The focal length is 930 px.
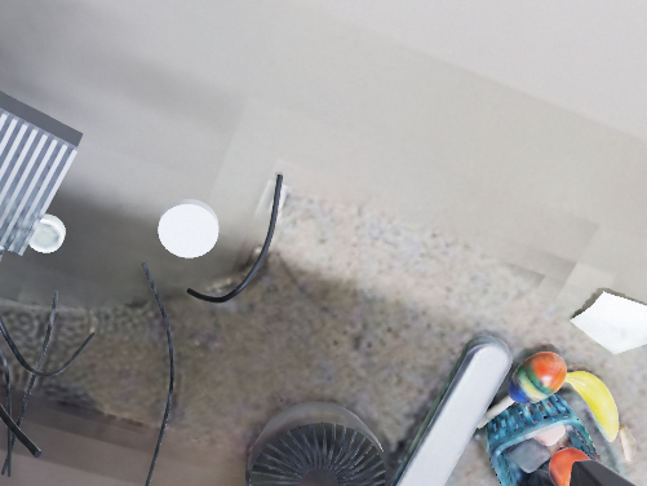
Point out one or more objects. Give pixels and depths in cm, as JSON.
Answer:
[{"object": "toy banana", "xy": [579, 379], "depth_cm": 135.7}, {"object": "maraca", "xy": [543, 375], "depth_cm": 131.3}, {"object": "small beige toy", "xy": [630, 447], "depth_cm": 144.5}]

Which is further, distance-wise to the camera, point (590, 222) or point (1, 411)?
point (590, 222)

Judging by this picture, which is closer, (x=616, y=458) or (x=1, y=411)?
(x=1, y=411)

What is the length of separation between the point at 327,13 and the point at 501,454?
0.732 m

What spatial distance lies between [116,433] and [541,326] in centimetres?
64.2

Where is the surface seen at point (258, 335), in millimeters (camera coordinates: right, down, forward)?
(-91, 131, 1314)

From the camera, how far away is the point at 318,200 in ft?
4.020

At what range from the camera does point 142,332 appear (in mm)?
1297

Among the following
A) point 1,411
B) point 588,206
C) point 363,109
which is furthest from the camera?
point 588,206

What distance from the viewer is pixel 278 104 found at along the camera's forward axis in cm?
116.0

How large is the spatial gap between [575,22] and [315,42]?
0.319 m

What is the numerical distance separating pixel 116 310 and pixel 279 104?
1.218 ft

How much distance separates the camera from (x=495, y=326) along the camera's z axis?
1.338 metres

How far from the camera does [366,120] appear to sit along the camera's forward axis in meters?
1.179

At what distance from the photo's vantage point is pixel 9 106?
79.4 cm

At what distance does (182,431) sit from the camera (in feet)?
4.529

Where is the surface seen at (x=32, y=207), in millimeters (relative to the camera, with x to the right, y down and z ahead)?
(-257, -31, 818)

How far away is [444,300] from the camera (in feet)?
4.301
